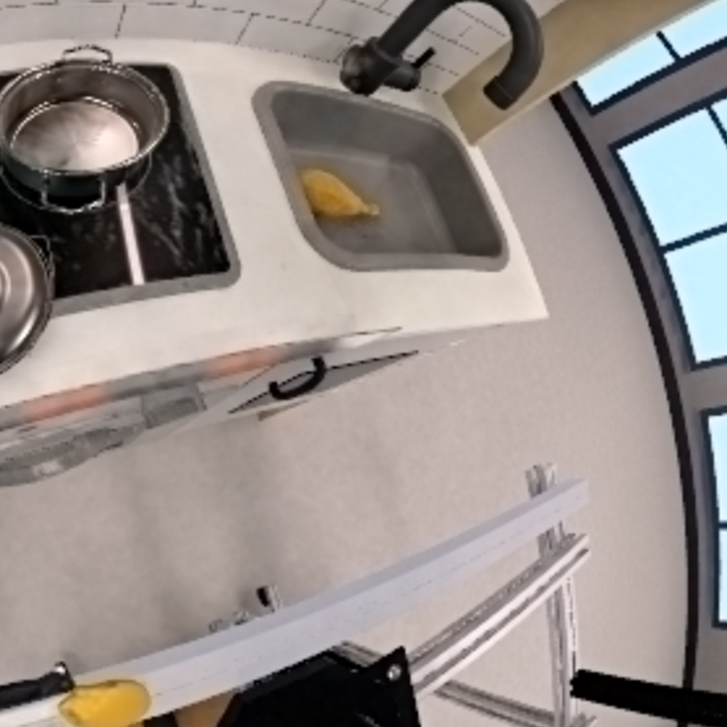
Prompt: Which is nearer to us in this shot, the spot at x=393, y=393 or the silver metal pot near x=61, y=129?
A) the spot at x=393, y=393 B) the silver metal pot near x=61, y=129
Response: B

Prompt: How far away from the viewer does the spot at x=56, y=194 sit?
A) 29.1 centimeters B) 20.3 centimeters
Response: B

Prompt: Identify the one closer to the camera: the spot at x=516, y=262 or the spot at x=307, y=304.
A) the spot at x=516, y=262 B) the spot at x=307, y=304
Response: B

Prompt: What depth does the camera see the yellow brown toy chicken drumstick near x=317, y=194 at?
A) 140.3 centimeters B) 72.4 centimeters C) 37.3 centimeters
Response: C

